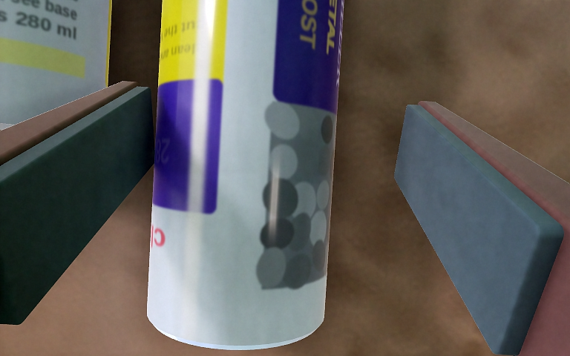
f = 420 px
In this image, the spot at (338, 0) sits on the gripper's right.
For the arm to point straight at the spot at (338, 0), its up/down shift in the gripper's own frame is 3 centimeters up.
